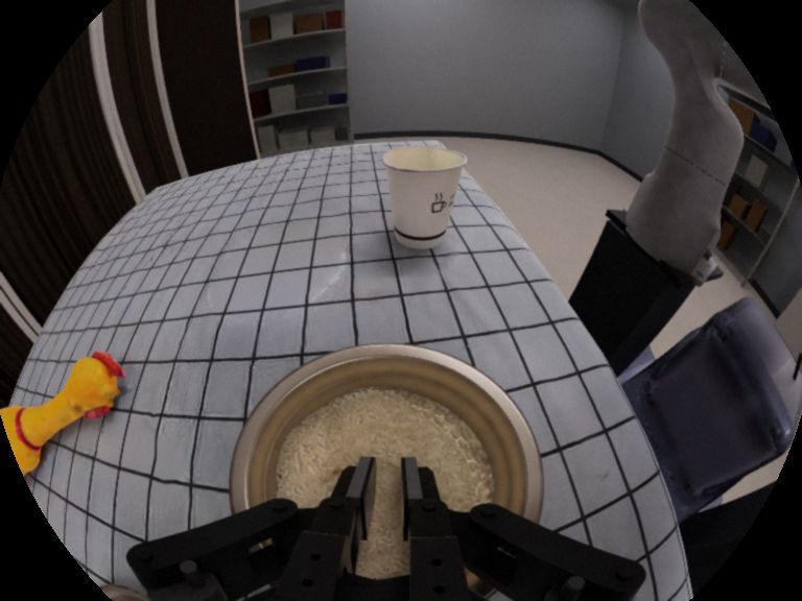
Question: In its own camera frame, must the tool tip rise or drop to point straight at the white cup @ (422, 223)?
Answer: up

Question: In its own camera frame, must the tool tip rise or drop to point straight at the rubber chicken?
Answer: up

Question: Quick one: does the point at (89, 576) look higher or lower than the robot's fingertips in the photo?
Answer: lower

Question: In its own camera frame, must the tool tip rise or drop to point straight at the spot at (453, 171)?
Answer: up

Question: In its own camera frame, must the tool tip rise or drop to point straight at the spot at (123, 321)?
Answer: up

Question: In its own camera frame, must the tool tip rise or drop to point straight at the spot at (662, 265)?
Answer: up

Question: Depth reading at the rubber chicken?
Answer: 12.8 centimeters

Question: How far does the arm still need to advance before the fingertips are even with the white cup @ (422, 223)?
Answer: 12.7 centimeters

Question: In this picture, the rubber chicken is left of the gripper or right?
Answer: left

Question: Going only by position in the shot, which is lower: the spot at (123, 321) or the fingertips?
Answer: the fingertips

